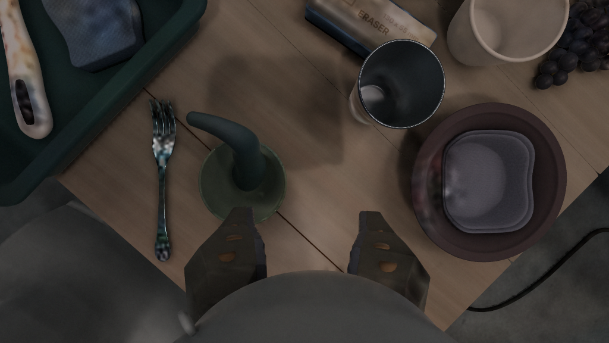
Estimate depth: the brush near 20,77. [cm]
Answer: 31.3 cm
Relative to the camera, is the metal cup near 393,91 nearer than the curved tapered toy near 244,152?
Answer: No
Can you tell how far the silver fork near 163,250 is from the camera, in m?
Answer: 0.353 m
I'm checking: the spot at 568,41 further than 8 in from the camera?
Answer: Yes
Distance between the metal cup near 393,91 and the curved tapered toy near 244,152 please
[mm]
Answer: 189 mm
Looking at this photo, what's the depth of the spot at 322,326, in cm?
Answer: 6.2 cm
